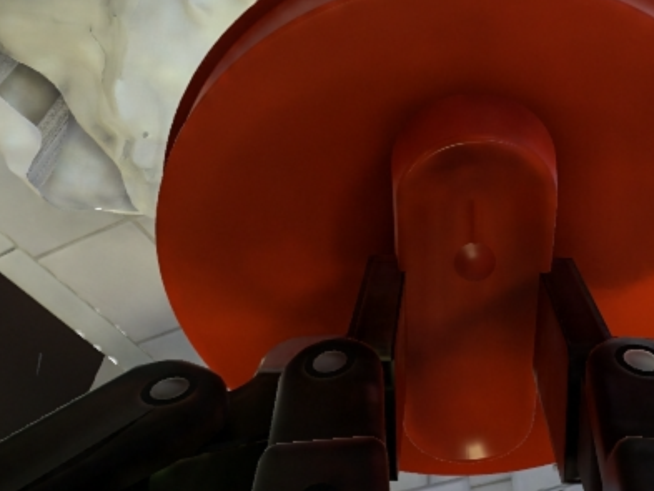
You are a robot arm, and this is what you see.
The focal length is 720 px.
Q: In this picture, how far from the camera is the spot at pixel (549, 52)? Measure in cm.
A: Roughly 10.9 centimetres
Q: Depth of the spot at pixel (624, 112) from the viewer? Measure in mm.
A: Roughly 113 millimetres
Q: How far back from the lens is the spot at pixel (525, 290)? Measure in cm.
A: Roughly 12.3 centimetres
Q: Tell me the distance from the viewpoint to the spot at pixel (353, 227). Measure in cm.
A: Roughly 13.4 centimetres
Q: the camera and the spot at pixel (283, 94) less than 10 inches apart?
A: Yes
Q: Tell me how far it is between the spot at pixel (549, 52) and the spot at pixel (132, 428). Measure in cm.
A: Roughly 7.9 centimetres
